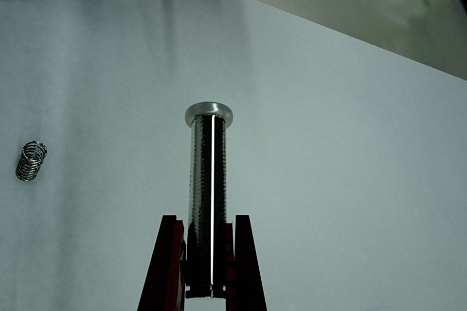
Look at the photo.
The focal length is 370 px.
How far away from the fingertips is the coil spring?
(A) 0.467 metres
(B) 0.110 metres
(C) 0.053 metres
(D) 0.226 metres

D

